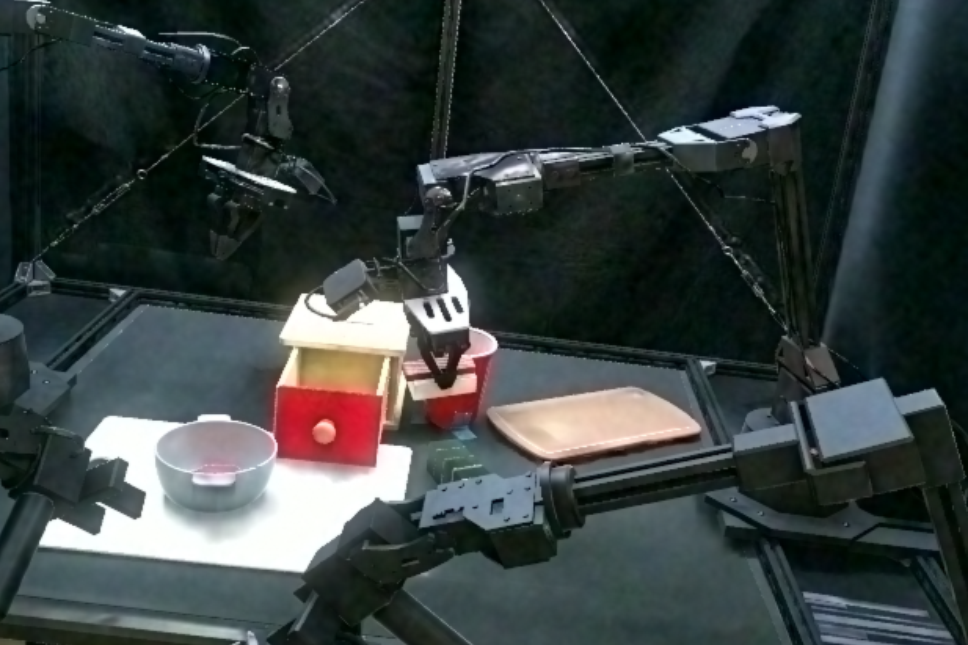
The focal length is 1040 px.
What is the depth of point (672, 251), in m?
1.568
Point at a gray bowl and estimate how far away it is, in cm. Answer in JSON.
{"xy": [232, 448], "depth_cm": 112.4}
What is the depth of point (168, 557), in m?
0.960
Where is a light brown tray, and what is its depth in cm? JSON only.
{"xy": [620, 408], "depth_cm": 141.7}
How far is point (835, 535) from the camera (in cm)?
109.4
